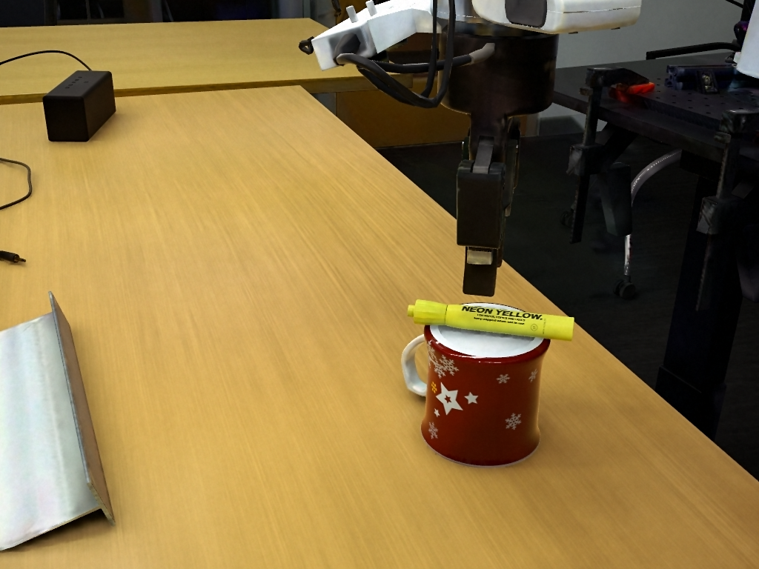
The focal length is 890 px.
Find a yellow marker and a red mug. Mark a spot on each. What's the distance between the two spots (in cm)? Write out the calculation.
Yellow marker: at (505, 324), depth ~ 64.1 cm
Red mug: at (496, 410), depth ~ 63.8 cm
Gap across the image ~ 6.2 cm
Depth gap = 64.1 - 63.8 = 0.3 cm
Distance = sqrt(gap across the image**2 + depth gap**2) = sqrt(6.2**2 + 0.3**2) = 6.2 cm
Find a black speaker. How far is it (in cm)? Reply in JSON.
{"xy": [90, 112], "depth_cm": 140.0}
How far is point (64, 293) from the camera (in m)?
0.910
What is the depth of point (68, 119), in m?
1.375
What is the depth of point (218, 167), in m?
1.289
